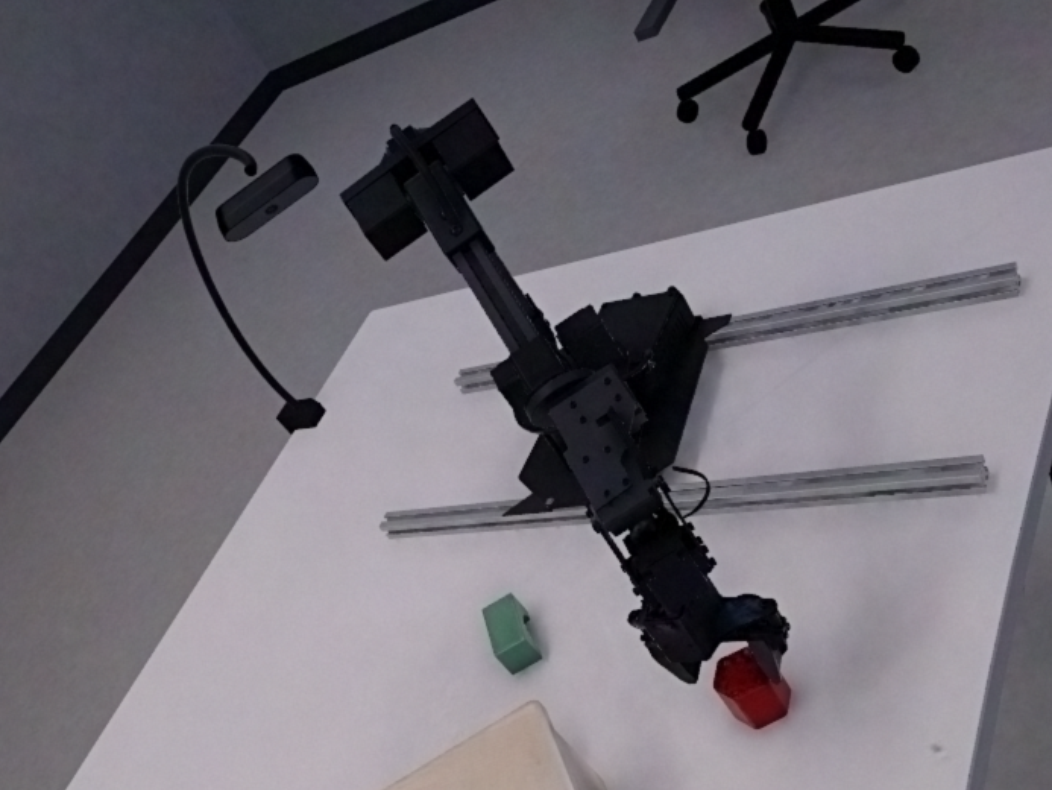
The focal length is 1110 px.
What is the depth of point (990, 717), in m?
0.697
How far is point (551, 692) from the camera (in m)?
0.889
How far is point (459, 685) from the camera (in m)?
0.950
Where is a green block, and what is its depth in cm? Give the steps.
Location: (510, 638)
Edge pixels: (499, 598), (522, 669)
Span in the image = √((522 - 499)² + (669 - 598)²) = 75 px
Real span ≈ 6.6 cm
Depth = focal length · real span / span in the image = 1110 · 6.6 / 75 = 97.7 cm
